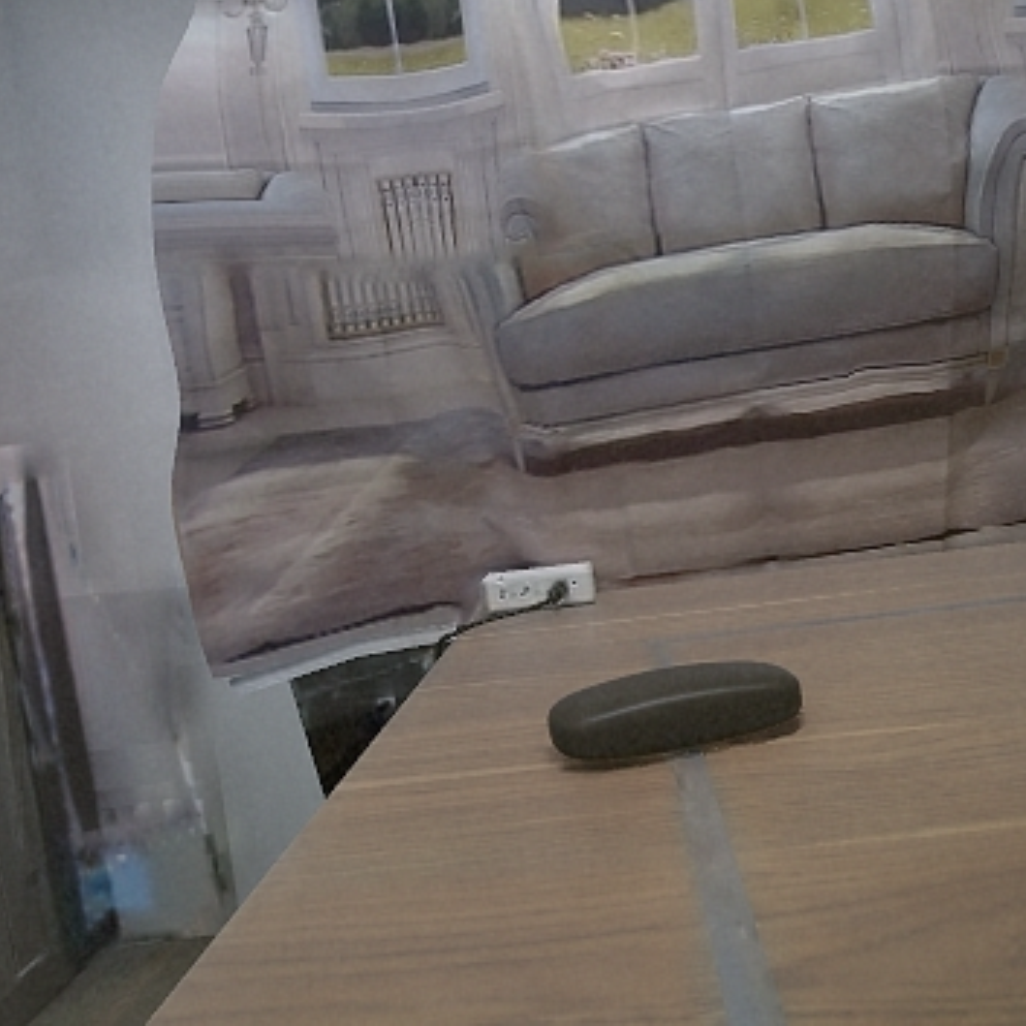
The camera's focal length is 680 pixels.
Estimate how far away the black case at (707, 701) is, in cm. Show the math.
Physical size ≈ 15.7 cm
Endpoints: (549, 733), (798, 683)
Apparent size = √((798 - 549)² + (733 - 683)²) = 254 px
Depth = focal length · physical size / apparent size = 680 · 15.7 / 254 = 42.0 cm
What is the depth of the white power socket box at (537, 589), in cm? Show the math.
Physical size ≈ 14.1 cm
Endpoints: (480, 596), (592, 583)
Apparent size = √((592 - 480)² + (596 - 583)²) = 113 px
Depth = focal length · physical size / apparent size = 680 · 14.1 / 113 = 84.8 cm
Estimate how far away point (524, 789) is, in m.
0.393
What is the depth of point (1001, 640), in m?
0.543
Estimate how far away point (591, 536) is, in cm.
91.6
